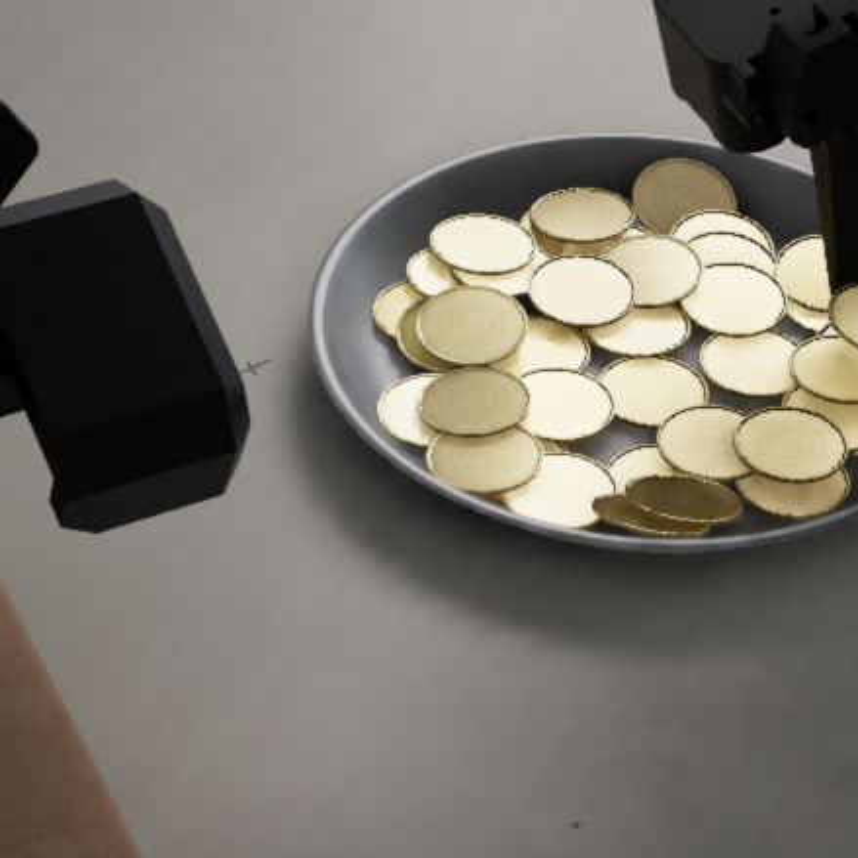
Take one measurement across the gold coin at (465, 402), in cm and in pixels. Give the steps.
Physical size ≈ 3.3 cm
Endpoints: (416, 402), (531, 402)
Size in the image = 531 − 416 = 115 px
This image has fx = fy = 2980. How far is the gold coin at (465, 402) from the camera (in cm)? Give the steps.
Depth = focal length × physical size / size in the image = 2980 × 3.3 / 115 = 85.5 cm
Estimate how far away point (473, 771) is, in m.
0.77
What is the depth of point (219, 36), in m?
1.02
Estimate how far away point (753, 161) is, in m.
0.96
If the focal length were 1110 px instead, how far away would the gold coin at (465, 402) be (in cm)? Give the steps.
Depth = focal length × physical size / size in the image = 1110 × 3.3 / 115 = 31.9 cm
